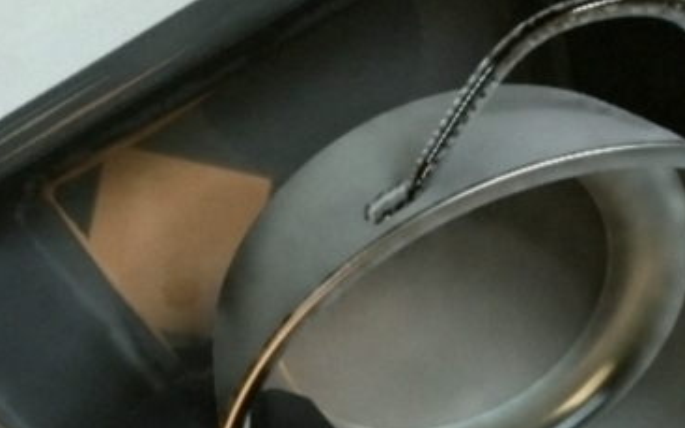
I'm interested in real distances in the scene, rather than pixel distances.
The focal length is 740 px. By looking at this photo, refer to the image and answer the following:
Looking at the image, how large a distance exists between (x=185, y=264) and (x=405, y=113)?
0.506 feet

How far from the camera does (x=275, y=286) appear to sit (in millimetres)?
122

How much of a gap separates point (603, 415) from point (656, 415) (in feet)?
0.04

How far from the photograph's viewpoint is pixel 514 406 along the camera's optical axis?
0.20 meters

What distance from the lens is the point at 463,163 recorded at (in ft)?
0.38

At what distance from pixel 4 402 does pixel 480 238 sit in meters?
0.15

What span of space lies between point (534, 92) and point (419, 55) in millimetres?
117

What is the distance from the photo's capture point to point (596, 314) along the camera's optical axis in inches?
7.55

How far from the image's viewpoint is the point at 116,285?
269 mm

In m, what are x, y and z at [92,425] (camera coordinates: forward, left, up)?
(0.245, 0.088, -0.074)

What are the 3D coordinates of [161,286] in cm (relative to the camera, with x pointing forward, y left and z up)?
(27.4, 6.9, -2.8)

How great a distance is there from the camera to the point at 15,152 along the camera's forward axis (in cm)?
17.2

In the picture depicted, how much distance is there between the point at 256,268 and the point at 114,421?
15.8cm

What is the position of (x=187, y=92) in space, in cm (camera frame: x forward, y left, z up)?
(24.1, 5.1, 4.0)

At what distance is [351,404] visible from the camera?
0.19 m

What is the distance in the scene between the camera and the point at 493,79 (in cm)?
10.9

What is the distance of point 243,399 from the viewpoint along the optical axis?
0.360 feet
